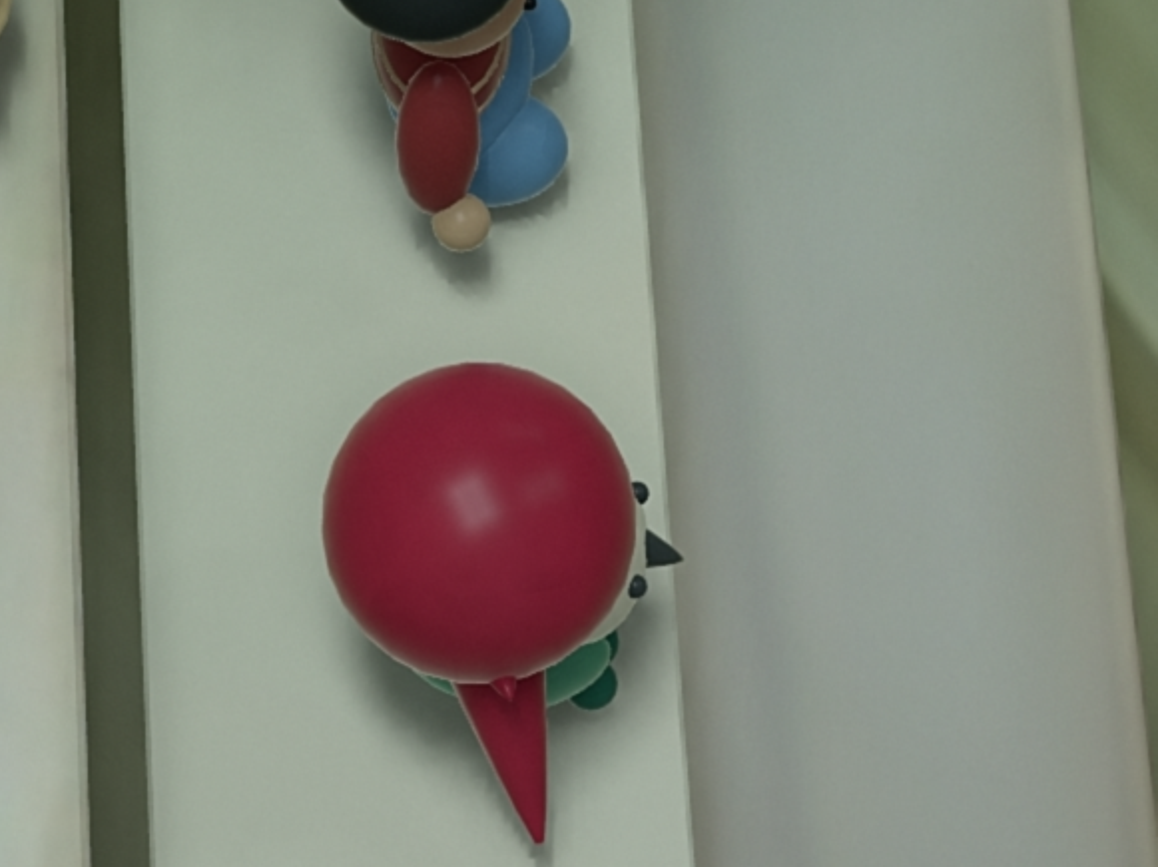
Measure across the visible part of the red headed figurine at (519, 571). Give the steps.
Real size ~ 3.2 cm
Edges: (405, 665), (631, 480)
Size in the image = sqrt((631 - 405)**2 + (665 - 480)**2) = 292 px
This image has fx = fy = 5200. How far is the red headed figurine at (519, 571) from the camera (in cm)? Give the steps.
Distance = focal length * real size / size in the image = 5200 * 3.2 / 292 = 57.0 cm
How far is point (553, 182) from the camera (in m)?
0.620
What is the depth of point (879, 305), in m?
0.685
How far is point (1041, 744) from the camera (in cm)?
66.4
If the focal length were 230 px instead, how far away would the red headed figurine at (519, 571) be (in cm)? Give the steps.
Distance = focal length * real size / size in the image = 230 * 3.2 / 292 = 2.5 cm
